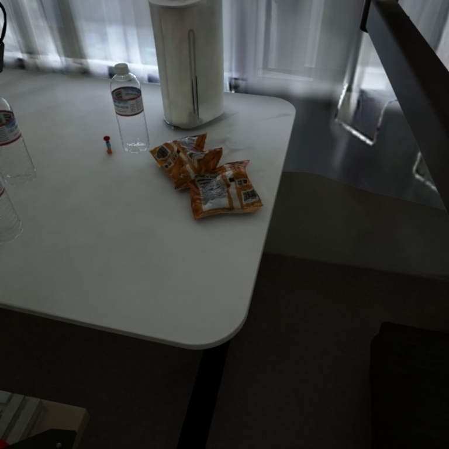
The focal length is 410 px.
Could you tell me the width of the water bottle at (128, 100) (centimeters)?
6.1 cm or so.
Looking at this photo, what's the depth of the snack bag at (223, 186) (centimeters)?
I'd estimate 81.4 cm.
What's the span of the water bottle at (128, 100) along its longest direction (centimeters)?
I'd say 17.5 cm.
